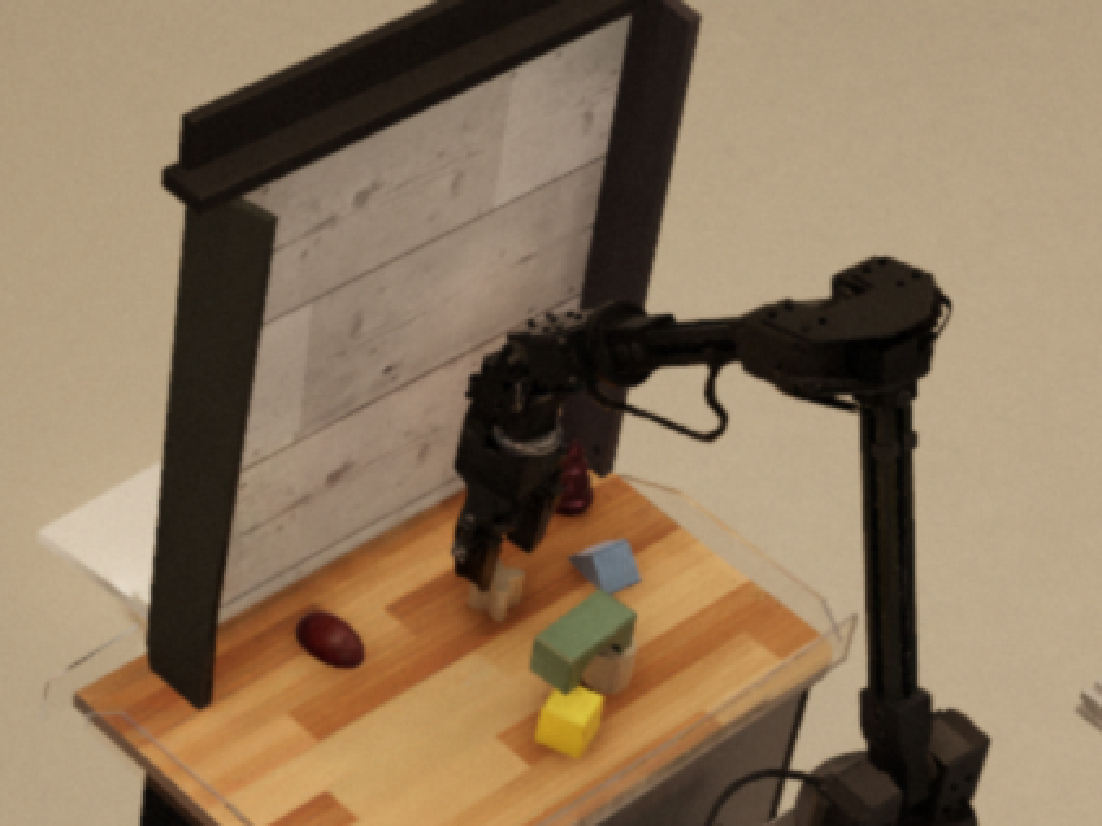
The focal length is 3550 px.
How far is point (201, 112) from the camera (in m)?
1.808
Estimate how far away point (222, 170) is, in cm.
183.2
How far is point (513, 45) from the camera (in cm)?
194.7
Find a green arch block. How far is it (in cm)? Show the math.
Pixel: (583, 637)
Edges: (538, 675), (626, 607)
Span in the image = sqrt((626 - 538)^2 + (675 - 607)^2) = 111 px
True span: about 6.7 cm
Depth = focal length * true span / span in the image = 3550 * 6.7 / 111 = 214.3 cm
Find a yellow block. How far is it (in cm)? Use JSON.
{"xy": [573, 728], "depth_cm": 207.4}
